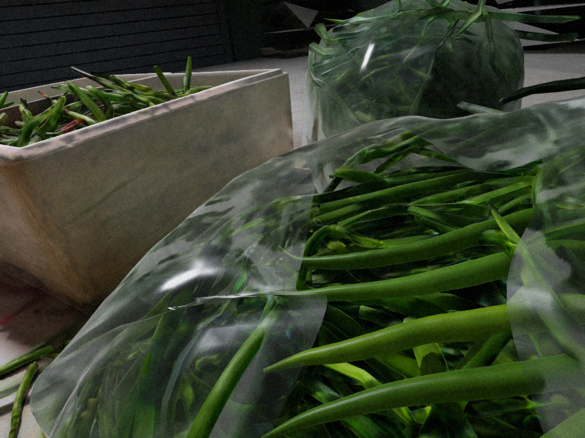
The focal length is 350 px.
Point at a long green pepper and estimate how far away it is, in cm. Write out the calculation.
Location: (462, 325)
Endpoints: (394, 325), (399, 351)
Span in the image = sqrt((399 - 394)^2 + (351 - 325)^2) = 26 px
Real span ≈ 1.2 cm
Distance from the camera = focal length * real span / span in the image = 350 * 1.2 / 26 = 16.2 cm
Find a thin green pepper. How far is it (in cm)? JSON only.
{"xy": [487, 266], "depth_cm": 17.3}
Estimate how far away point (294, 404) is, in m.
0.171
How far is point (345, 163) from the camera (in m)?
0.327
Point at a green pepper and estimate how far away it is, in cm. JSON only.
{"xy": [21, 392], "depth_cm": 41.0}
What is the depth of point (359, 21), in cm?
48.0
